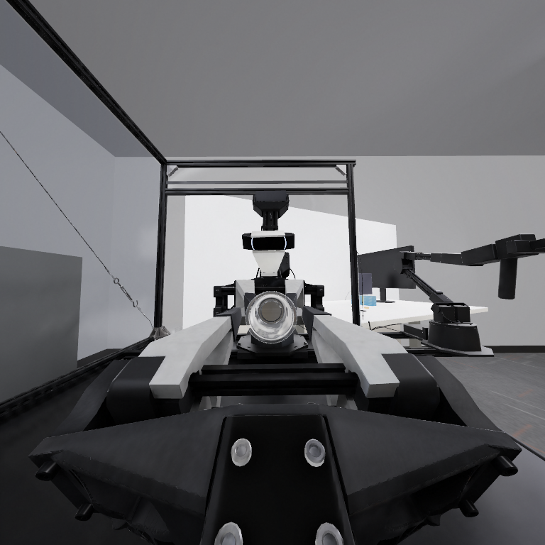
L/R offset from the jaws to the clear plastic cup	left 0.9 centimetres
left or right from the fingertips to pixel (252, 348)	left
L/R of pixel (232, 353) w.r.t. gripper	left
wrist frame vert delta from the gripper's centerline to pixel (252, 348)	down 28.0 centimetres
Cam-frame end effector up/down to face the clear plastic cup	down
